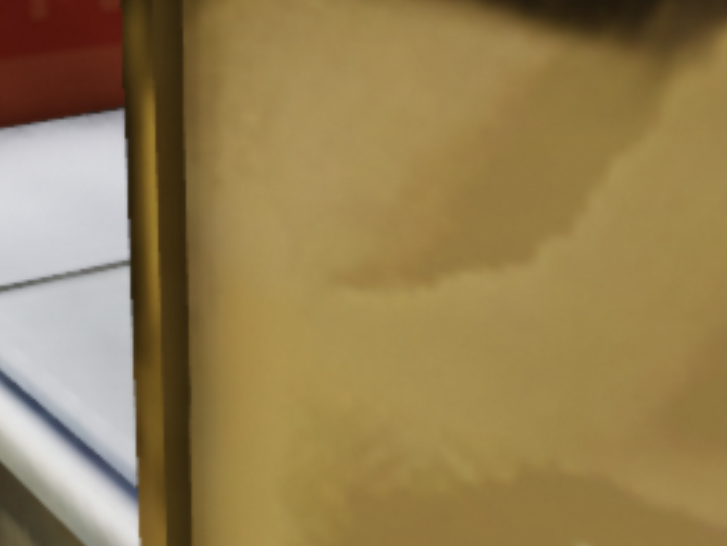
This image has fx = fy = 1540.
The depth of the point at (289, 112) is 111 mm.
From the lens, the point at (173, 533) is about 125 mm away.
The depth at the point at (267, 62) is 111 mm.
From the look of it, the point at (389, 4) is 105 mm from the camera.
The distance separating the point at (389, 4) and the point at (312, 214) is roughly 17 mm.
In camera coordinates, the point at (417, 4) has a depth of 104 mm.
The range from the camera to the point at (312, 214) is 113 mm.
From the point at (173, 533) to the point at (359, 311) it is 27 mm.
